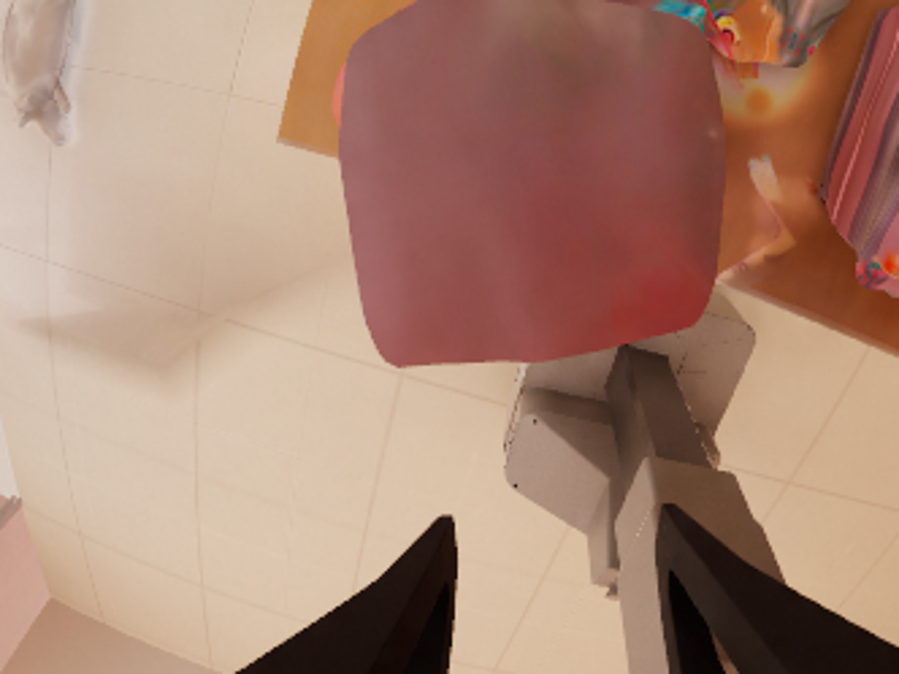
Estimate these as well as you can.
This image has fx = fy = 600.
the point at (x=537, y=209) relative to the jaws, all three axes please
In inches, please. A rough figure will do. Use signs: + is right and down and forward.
+0, -1, +7
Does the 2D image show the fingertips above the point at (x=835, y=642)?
yes
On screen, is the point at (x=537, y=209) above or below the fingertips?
above
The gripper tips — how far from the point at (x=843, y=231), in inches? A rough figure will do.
15
